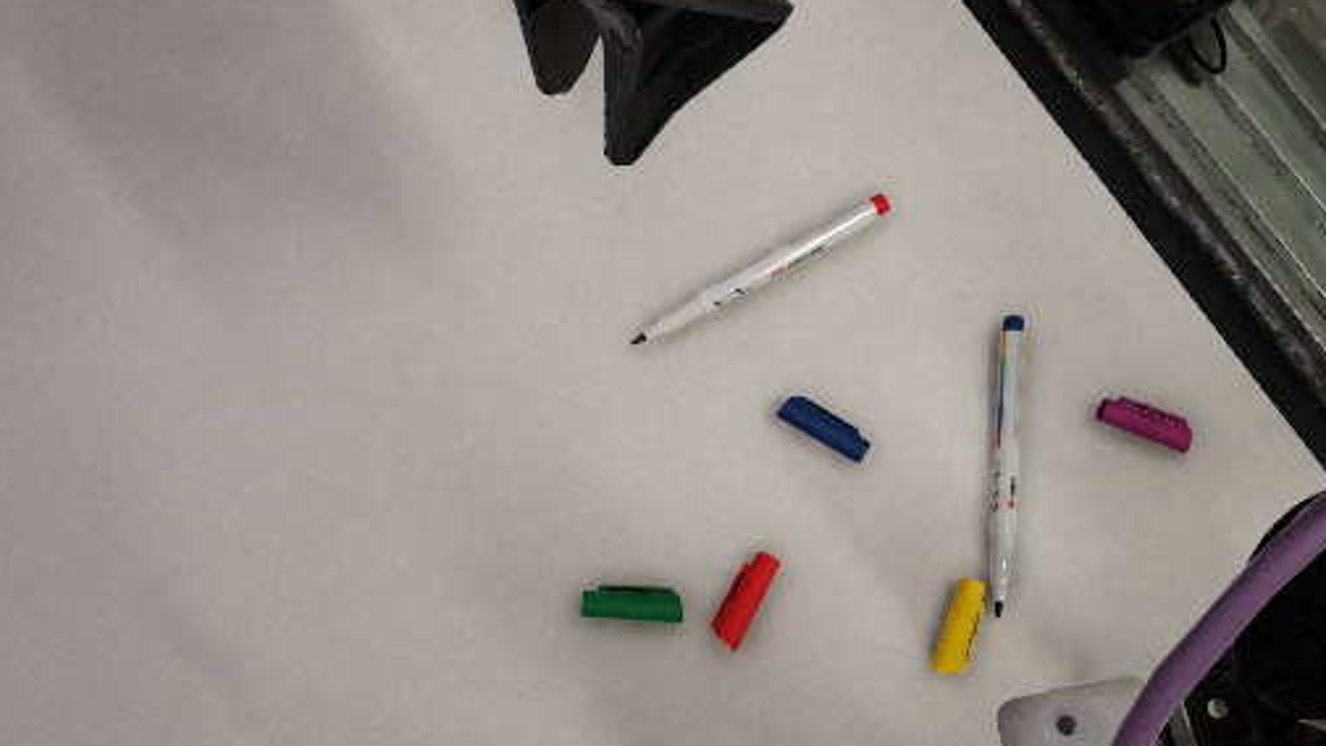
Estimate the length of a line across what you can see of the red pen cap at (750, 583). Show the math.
True size ≈ 4.1 cm
Opposite edges: (722, 640), (766, 551)
Size in pixels = √((766 - 722)² + (640 - 551)²) = 99 px
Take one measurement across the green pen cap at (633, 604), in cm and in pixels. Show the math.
True size ≈ 4.0 cm
Opposite edges: (583, 604), (682, 604)
Size in pixels = 682 - 583 = 99 px
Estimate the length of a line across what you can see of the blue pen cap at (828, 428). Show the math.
True size ≈ 4.1 cm
Opposite edges: (785, 403), (867, 451)
Size in pixels = √((867 - 785)² + (451 - 403)²) = 95 px
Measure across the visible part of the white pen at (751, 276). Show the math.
True size ≈ 13.5 cm
Opposite edges: (632, 343), (887, 200)
Size in pixels = √((887 - 632)² + (343 - 200)²) = 292 px
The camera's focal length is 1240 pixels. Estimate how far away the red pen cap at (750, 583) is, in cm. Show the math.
Distance = focal length · true size / size in pixels = 1240 · 4.1 / 99 = 51.4 cm
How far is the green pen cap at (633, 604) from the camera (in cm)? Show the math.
Distance = focal length · true size / size in pixels = 1240 · 4.0 / 99 = 50.1 cm
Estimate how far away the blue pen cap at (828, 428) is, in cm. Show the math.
Distance = focal length · true size / size in pixels = 1240 · 4.1 / 95 = 53.5 cm
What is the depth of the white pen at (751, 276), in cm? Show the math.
Distance = focal length · true size / size in pixels = 1240 · 13.5 / 292 = 57.3 cm
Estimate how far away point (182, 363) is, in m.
0.521
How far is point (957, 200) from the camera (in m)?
0.576
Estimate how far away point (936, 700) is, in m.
0.517
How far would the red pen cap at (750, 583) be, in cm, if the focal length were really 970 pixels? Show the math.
Distance = focal length · true size / size in pixels = 970 · 4.1 / 99 = 40.2 cm
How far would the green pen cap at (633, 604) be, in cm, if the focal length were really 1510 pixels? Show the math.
Distance = focal length · true size / size in pixels = 1510 · 4.0 / 99 = 61.0 cm
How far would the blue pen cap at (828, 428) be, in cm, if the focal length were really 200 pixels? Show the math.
Distance = focal length · true size / size in pixels = 200 · 4.1 / 95 = 8.6 cm
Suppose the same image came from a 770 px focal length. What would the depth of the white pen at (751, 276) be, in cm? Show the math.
Distance = focal length · true size / size in pixels = 770 · 13.5 / 292 = 35.6 cm
